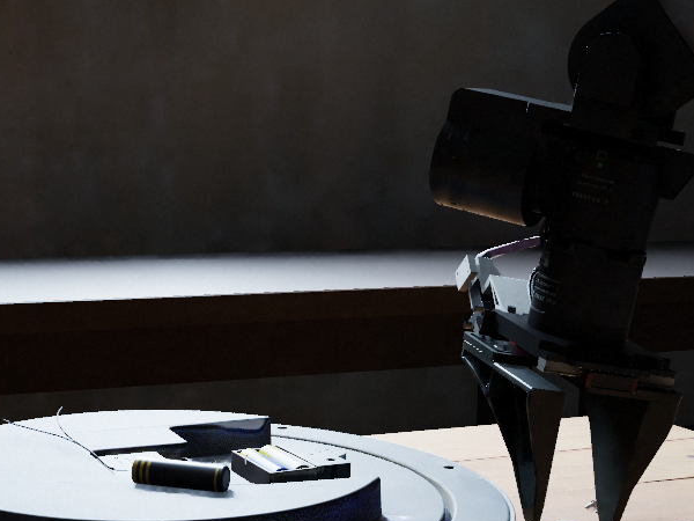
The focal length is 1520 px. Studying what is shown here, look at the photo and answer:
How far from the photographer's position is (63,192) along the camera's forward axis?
152.6cm

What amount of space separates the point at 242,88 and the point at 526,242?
67.5 cm

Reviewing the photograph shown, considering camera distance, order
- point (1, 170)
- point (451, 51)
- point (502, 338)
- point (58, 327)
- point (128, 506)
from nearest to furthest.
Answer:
point (128, 506)
point (502, 338)
point (58, 327)
point (1, 170)
point (451, 51)

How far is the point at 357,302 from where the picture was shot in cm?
133.3

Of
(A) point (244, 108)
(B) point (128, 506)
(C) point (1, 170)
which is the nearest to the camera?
(B) point (128, 506)

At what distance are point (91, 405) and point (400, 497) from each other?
30.82 inches

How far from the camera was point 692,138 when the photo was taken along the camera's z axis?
1.868 metres

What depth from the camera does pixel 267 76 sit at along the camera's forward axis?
1610 millimetres

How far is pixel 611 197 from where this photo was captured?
828 mm

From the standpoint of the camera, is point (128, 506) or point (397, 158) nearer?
point (128, 506)

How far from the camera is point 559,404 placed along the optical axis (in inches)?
32.12

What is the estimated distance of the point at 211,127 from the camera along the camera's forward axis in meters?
1.588

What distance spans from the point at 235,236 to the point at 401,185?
0.676 feet

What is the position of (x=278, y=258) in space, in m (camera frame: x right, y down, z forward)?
(-0.070, -0.002, 1.555)

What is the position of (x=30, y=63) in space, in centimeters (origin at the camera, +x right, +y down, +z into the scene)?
(-31.2, -19.4, 149.7)

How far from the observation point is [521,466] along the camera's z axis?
848 mm

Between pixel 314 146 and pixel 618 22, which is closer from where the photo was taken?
pixel 618 22

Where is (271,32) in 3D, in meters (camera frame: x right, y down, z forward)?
(-0.080, -0.240, 1.606)

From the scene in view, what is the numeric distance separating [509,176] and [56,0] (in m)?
0.780

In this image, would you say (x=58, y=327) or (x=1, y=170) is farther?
(x=1, y=170)

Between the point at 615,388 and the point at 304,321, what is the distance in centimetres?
57.7

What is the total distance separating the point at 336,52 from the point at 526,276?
1.159ft

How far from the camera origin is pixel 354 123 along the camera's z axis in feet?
5.451
